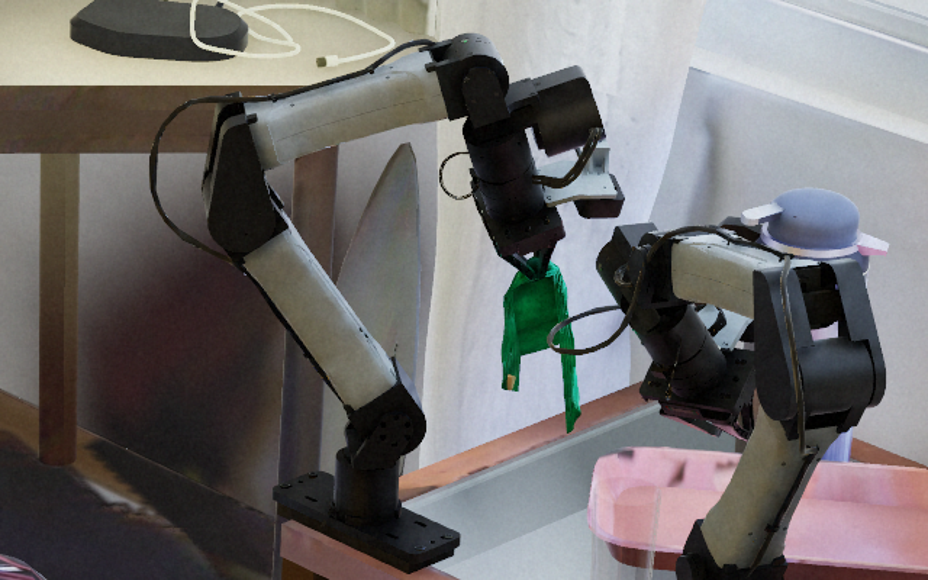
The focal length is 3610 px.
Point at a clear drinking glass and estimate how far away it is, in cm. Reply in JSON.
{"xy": [627, 551], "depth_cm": 330.1}
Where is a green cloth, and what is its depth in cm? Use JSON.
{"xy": [531, 300], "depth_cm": 353.0}
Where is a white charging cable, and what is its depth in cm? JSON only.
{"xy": [321, 63], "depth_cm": 385.3}
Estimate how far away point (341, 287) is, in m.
4.100
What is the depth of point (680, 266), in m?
3.159
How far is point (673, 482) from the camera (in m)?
3.637
